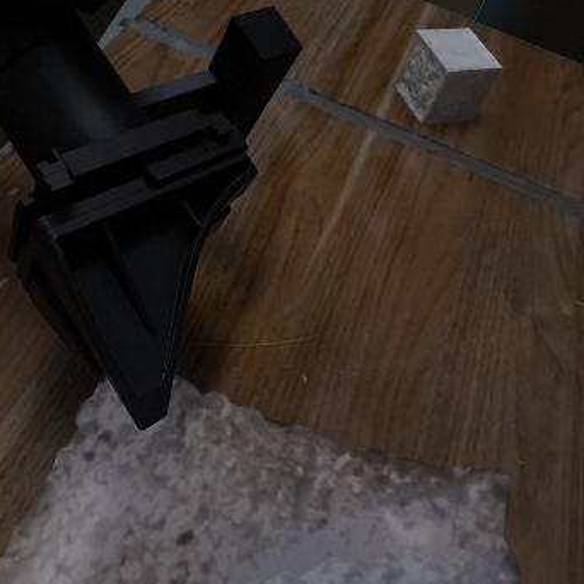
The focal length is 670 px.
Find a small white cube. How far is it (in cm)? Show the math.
Location: (456, 87)
Opposite edges: (418, 122), (471, 29)
Apparent size = sqrt((471 - 418)^2 + (122 - 29)^2) = 107 px
Real size ≈ 8.5 cm
Depth = focal length * real size / apparent size = 670 * 8.5 / 107 = 53.2 cm
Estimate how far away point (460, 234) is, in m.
0.48
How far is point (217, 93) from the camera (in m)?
0.33
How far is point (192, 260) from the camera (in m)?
0.27
